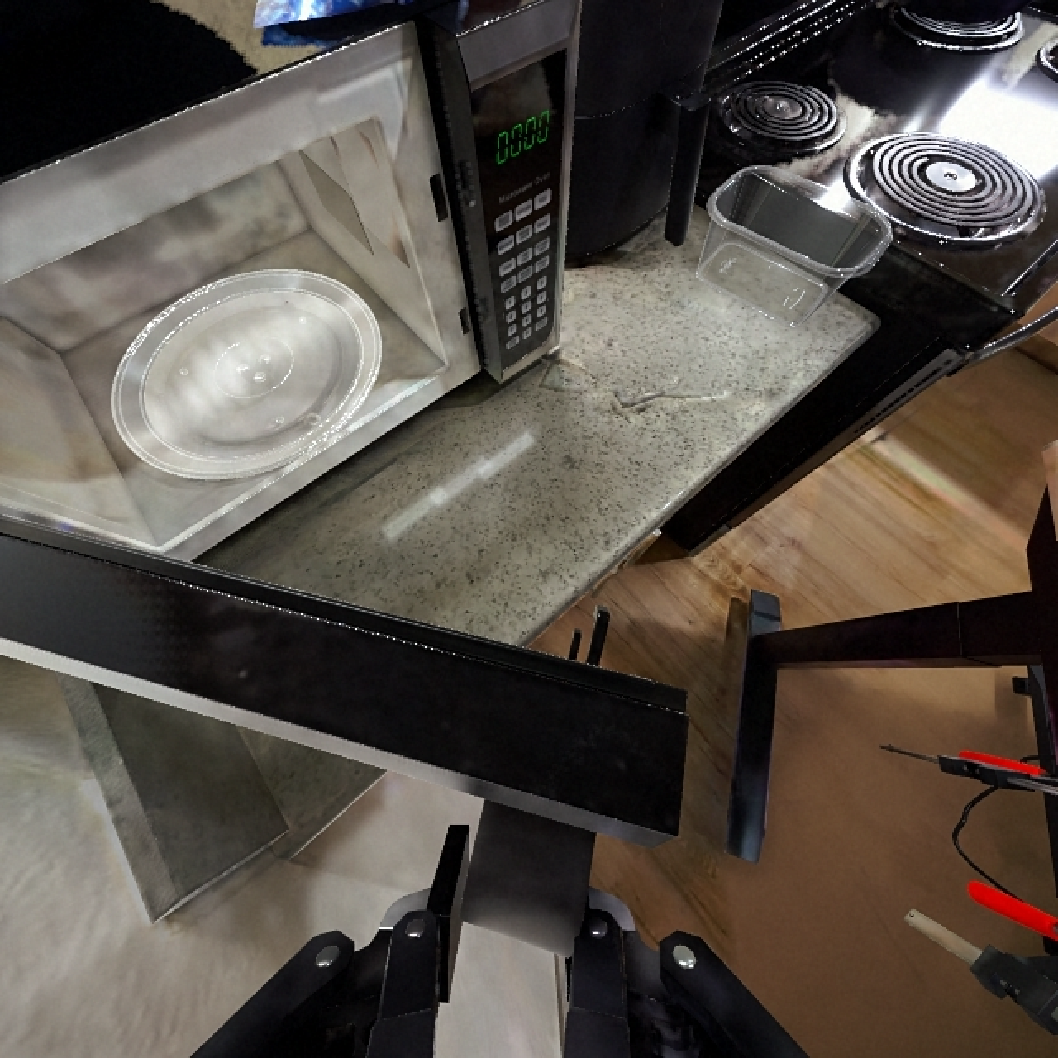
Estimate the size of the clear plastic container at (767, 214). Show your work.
Actual span: about 18.4 cm
Opposite edges: (705, 204), (853, 277)
Span in the image = sqrt((853 - 705)^2 + (277 - 204)^2) = 165 px
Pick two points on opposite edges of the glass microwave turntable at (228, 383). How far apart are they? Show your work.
Actual span: about 27.5 cm
Opposite edges: (120, 437), (371, 312)
Span in the image = sqrt((371 - 120)^2 + (437 - 312)^2) = 280 px
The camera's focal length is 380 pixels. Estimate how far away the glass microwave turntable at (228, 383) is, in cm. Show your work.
Distance = focal length * actual span / span in the image = 380 * 27.5 / 280 = 37.3 cm
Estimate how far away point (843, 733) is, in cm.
109.4
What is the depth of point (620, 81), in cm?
36.8
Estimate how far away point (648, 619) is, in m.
1.212
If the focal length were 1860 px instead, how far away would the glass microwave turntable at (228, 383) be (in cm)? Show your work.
Distance = focal length * actual span / span in the image = 1860 * 27.5 / 280 = 182.7 cm
